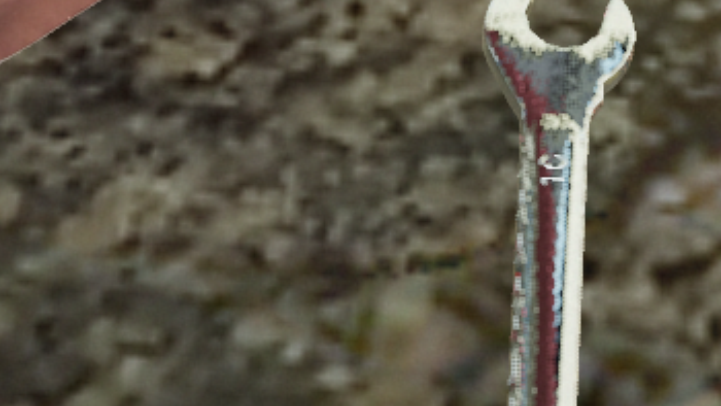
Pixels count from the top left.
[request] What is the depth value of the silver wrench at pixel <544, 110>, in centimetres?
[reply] 26.4
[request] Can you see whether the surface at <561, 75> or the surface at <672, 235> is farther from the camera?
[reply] surface at <672, 235>
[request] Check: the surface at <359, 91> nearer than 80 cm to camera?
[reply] yep
